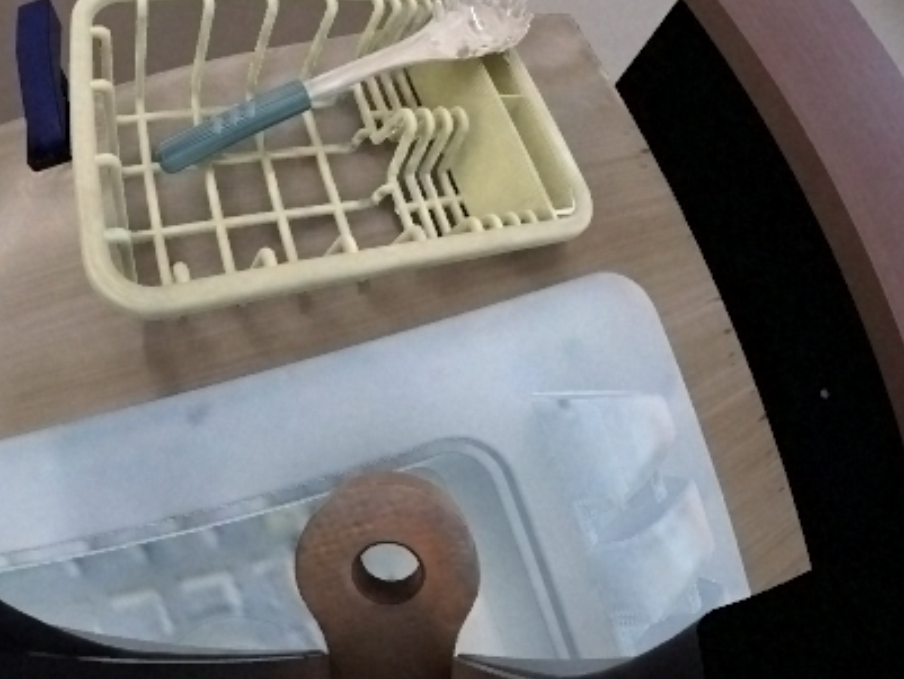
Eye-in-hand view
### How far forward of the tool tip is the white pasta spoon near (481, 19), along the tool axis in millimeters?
173

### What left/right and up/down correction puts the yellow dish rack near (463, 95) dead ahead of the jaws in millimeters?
right: 24, then up: 125

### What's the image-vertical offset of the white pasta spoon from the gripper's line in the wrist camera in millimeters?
up: 160

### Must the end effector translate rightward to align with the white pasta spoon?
yes

